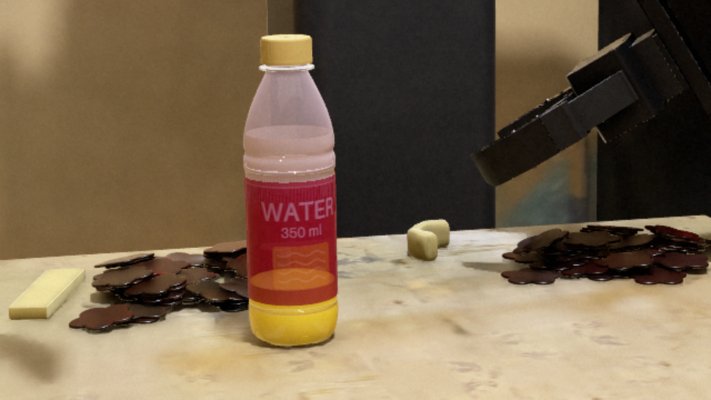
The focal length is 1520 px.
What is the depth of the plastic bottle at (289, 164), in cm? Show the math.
Physical size ≈ 16.5 cm
Endpoints: (287, 65), (293, 345)
Size in pixels = √((293 − 287)² + (345 − 65)²) = 280 px
Depth = focal length × physical size / size in pixels = 1520 × 16.5 / 280 = 89.6 cm
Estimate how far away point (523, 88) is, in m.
1.809
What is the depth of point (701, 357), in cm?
87.3
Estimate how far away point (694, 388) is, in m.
0.822
